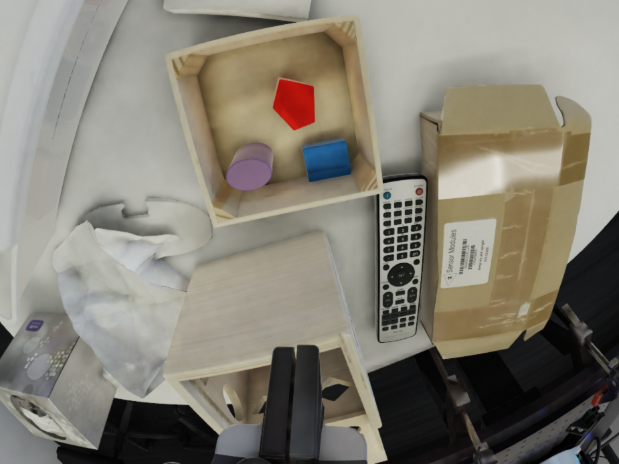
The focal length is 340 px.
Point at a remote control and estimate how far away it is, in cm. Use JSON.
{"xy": [401, 240], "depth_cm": 32.3}
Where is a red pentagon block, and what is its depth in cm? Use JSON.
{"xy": [296, 108], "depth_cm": 22.6}
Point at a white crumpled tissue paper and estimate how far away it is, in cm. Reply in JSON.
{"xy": [116, 294], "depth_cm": 31.5}
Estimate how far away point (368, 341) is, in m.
0.409
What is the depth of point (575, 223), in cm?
29.1
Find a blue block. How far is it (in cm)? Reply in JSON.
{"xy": [337, 163], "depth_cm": 28.3}
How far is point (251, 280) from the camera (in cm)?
28.3
